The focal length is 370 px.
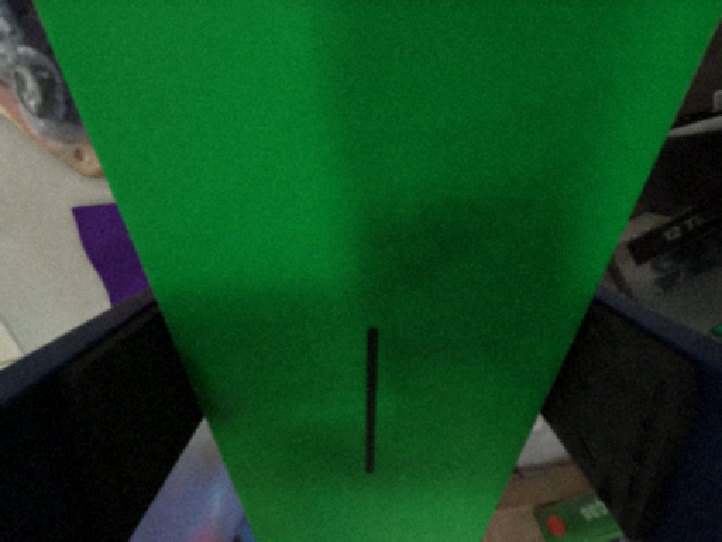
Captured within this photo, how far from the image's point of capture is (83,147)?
0.830 ft

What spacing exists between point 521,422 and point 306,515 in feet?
0.192

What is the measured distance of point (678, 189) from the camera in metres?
0.242

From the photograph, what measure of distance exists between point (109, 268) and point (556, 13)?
328mm

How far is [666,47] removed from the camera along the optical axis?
1.34 inches

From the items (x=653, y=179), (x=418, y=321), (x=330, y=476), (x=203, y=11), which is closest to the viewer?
(x=203, y=11)

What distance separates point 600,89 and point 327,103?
0.027 metres

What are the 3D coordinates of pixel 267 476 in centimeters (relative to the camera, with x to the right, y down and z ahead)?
(-2.0, 4.4, 8.0)

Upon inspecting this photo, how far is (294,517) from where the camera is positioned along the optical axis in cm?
9.2

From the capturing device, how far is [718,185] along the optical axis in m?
0.225

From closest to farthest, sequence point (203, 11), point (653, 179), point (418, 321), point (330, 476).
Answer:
point (203, 11) < point (418, 321) < point (330, 476) < point (653, 179)

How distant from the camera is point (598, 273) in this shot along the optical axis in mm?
49

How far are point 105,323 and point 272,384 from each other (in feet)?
0.086

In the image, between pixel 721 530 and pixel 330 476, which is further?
pixel 330 476

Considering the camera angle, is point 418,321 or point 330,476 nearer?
point 418,321

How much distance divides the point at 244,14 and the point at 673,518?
70mm

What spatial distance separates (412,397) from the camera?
2.52 inches

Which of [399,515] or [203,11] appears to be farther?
[399,515]

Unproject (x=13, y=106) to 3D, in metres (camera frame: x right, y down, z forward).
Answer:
(-0.234, -0.111, 0.250)

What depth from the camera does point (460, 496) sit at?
0.085m

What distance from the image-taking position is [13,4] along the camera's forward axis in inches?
7.79

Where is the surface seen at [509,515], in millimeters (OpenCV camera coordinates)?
(176, 290, 439)

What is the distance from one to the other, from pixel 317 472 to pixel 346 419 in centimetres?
2.0
